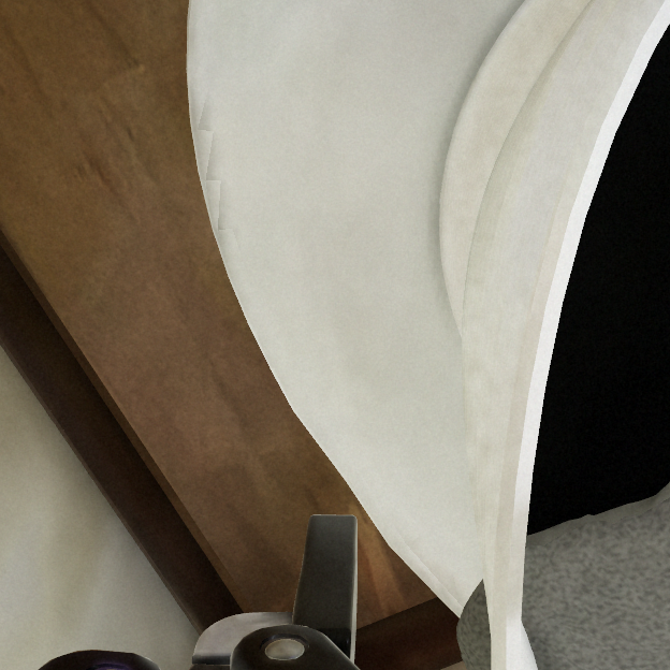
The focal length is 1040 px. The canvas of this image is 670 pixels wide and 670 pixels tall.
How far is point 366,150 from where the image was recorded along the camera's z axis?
513mm

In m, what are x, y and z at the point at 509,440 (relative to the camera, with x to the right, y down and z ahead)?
(0.028, 0.017, 0.168)

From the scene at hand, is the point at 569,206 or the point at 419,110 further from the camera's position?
the point at 419,110

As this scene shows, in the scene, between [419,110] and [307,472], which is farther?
[307,472]

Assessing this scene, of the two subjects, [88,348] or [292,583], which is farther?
[292,583]

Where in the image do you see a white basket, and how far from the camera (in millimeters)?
(582, 34), 217 millimeters

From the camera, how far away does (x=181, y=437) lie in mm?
1064

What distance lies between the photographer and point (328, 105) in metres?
0.505

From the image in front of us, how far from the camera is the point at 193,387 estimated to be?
1.042 meters

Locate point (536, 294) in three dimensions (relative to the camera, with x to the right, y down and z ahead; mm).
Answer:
(31, -6, 161)

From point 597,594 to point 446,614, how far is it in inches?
33.46

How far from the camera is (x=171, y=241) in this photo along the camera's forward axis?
98.3cm

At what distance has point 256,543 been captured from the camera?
111.5 cm

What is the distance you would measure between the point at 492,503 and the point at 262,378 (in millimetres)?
835

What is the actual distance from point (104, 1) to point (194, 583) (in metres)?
0.553

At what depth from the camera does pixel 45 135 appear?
3.104 ft

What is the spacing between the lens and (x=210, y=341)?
3.356 feet

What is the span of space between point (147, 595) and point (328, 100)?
59.6 cm
